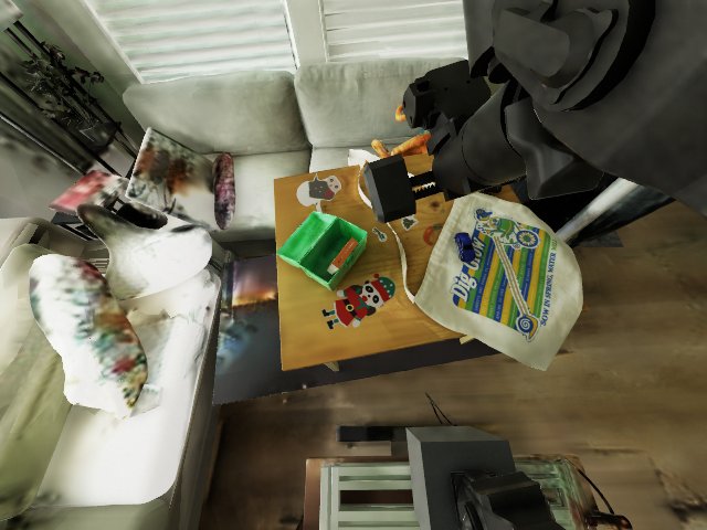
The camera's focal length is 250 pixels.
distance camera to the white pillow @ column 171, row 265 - 105.4 centimetres.
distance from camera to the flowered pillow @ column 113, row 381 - 87.3 centimetres.
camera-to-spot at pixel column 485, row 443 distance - 39.2 centimetres.
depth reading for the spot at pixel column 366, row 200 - 61.7 centimetres.
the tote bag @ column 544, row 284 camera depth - 49.8 centimetres.
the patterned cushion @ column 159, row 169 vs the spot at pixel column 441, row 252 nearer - The spot at pixel column 441, row 252.
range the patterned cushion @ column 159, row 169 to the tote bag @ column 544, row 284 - 146.5 centimetres.
